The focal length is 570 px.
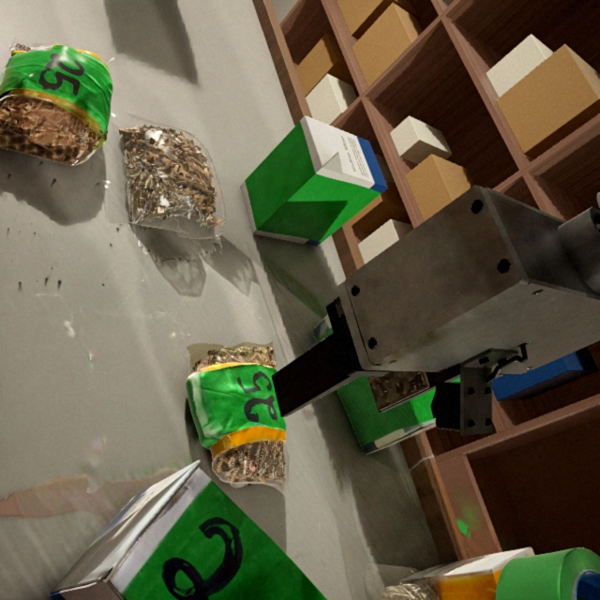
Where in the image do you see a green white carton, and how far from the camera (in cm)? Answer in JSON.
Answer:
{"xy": [318, 164], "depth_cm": 51.9}

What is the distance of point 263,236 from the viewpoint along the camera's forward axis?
0.59m

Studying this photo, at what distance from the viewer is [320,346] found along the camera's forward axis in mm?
313

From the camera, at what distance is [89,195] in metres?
0.48

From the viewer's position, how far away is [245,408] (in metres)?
0.41

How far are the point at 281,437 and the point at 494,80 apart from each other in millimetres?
1428

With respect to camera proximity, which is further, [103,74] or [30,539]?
[103,74]

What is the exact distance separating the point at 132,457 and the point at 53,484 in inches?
2.15

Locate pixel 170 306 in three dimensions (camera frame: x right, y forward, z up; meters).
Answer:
(-0.107, 0.474, -0.005)

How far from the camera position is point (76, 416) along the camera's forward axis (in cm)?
38.0

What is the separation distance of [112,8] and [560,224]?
55.3 cm

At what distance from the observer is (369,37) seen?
1870mm

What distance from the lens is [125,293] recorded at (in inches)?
17.78

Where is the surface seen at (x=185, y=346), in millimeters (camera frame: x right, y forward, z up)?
(-93, 464, -38)

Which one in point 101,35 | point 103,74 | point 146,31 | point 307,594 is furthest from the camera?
point 146,31

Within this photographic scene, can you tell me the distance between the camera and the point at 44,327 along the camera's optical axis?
1.299 feet

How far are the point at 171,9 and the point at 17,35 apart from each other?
0.764ft

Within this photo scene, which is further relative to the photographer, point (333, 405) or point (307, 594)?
point (333, 405)
